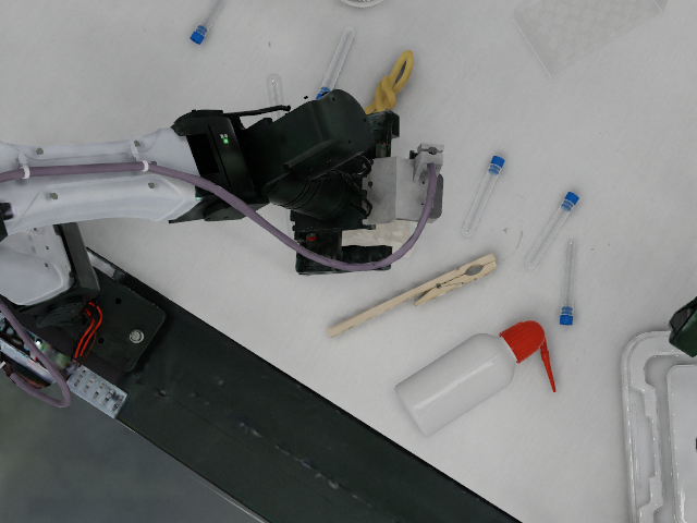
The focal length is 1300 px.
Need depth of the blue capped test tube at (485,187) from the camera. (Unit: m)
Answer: 1.27 m
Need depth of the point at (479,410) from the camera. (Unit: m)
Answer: 1.25 m
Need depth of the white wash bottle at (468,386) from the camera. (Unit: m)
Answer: 1.20 m
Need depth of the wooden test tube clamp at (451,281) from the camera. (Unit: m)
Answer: 1.26 m
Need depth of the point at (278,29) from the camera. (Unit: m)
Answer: 1.33 m
